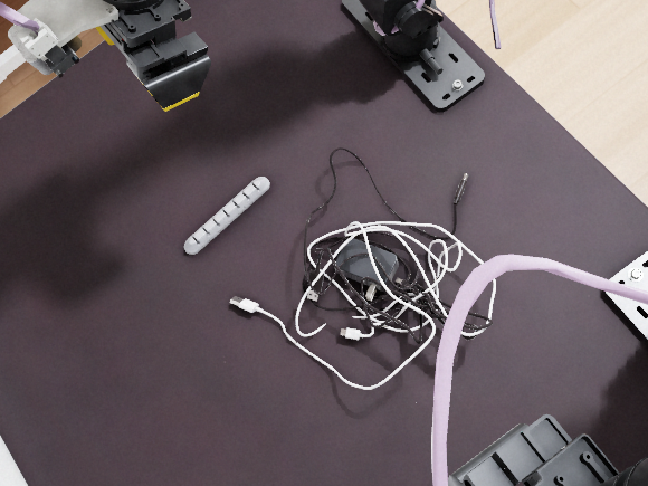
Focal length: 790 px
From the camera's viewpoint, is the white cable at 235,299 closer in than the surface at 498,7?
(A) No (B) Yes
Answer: B
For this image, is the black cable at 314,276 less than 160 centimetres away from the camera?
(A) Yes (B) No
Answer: A
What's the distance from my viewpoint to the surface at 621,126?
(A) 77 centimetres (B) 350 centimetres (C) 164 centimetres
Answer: C
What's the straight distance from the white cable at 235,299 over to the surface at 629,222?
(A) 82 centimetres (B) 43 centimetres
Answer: B
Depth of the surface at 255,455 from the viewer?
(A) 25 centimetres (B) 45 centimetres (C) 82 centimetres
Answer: C
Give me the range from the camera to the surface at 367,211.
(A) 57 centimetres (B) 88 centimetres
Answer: B
